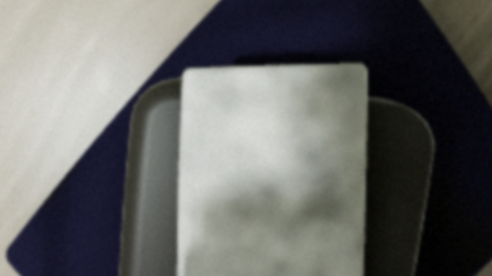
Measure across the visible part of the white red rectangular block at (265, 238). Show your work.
Physical size ≈ 4.7 cm
Edges: (177, 237), (363, 241)
Size in the image = sqrt((363 - 177)^2 + (241 - 237)^2) = 186 px
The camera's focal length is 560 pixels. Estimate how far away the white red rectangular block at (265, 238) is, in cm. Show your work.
Depth = focal length * physical size / size in the image = 560 * 4.7 / 186 = 14.2 cm
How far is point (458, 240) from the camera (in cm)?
18.0
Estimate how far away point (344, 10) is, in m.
0.17
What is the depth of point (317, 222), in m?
0.14
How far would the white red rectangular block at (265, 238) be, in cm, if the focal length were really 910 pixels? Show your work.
Depth = focal length * physical size / size in the image = 910 * 4.7 / 186 = 23.0 cm
